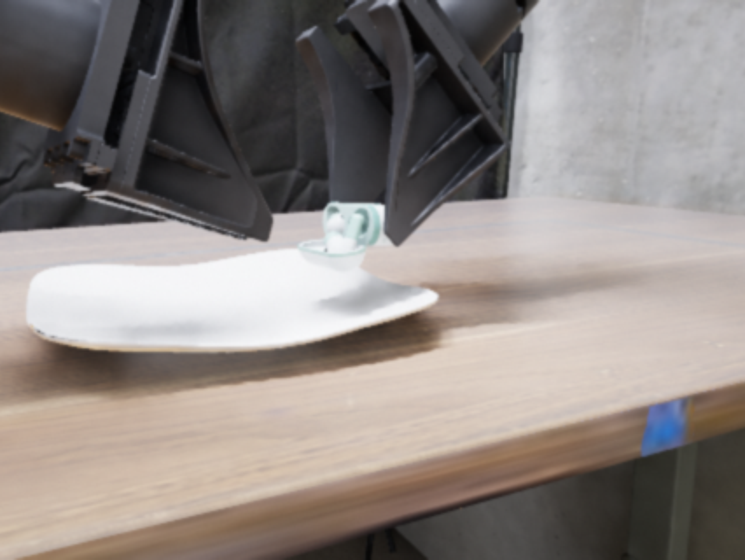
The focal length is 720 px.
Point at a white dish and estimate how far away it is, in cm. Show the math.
Location: (74, 305)
Opposite edges: (26, 318), (421, 288)
Size in the image = sqrt((421 - 26)**2 + (318 - 288)**2) = 396 px
Physical size ~ 22.0 cm
Depth = focal length * physical size / size in the image = 720 * 22.0 / 396 = 40.0 cm
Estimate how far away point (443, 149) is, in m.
0.377
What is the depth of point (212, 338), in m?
0.363
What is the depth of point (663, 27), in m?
1.001
